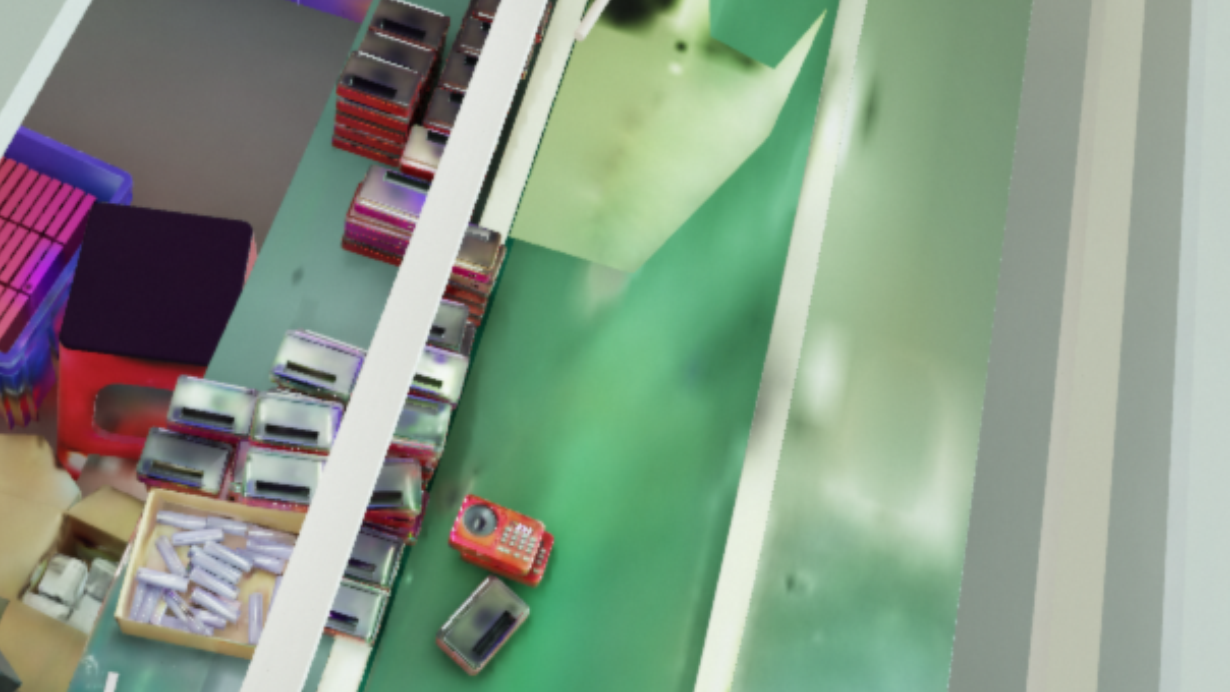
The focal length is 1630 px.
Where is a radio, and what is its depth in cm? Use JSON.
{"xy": [508, 548], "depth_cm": 212.3}
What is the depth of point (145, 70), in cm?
342.8
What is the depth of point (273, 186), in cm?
331.4
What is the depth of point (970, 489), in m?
2.33
